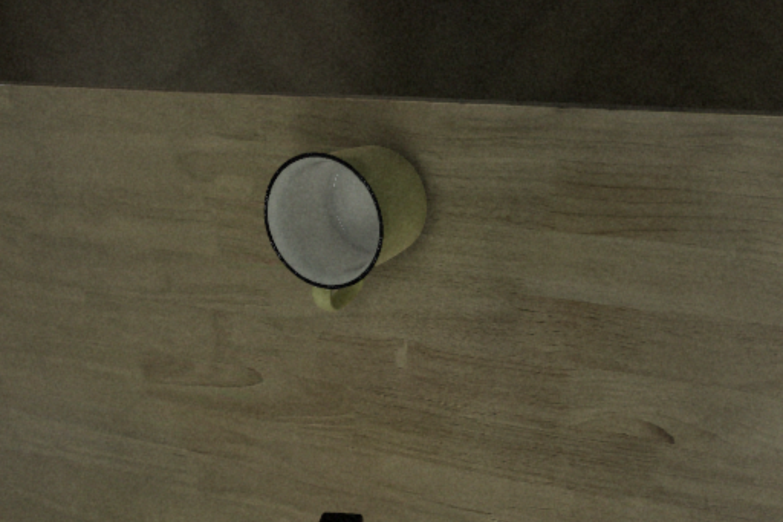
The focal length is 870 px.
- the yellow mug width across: 12cm
